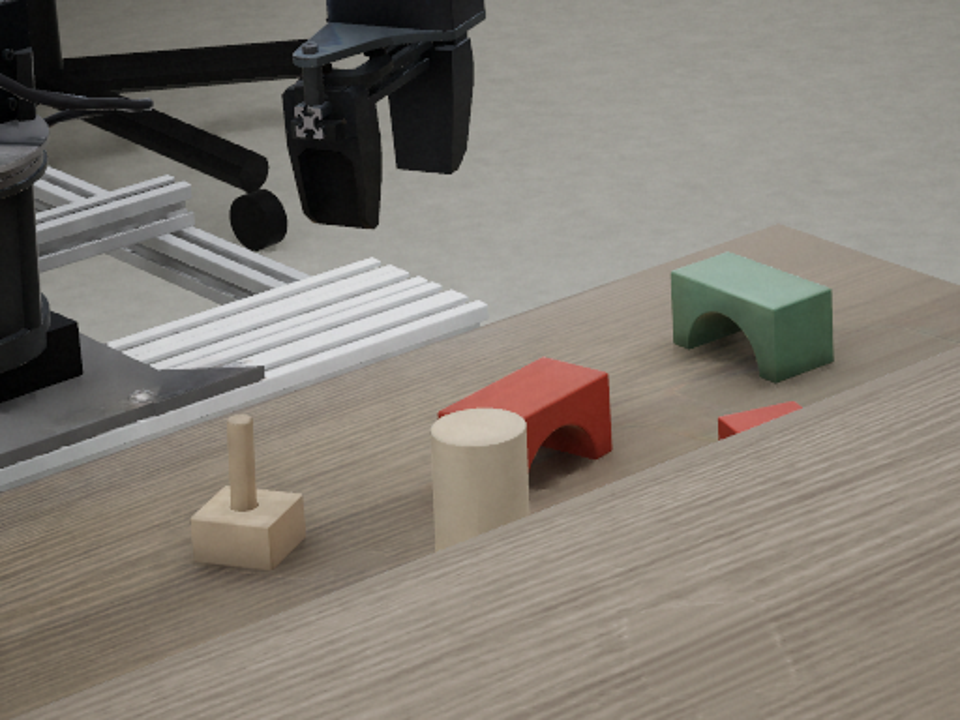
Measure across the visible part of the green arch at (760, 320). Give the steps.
Physical size ≈ 6.8 cm
Opposite edges: (671, 288), (834, 347)
Apparent size = sqrt((834 - 671)^2 + (347 - 288)^2) = 173 px
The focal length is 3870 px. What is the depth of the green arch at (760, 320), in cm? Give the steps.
Distance from the camera = focal length * physical size / apparent size = 3870 * 6.8 / 173 = 152.1 cm
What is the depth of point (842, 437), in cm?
106.0
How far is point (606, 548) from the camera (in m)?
1.003
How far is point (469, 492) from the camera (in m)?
1.189
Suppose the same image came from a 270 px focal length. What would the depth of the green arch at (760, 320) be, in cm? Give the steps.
Distance from the camera = focal length * physical size / apparent size = 270 * 6.8 / 173 = 10.6 cm
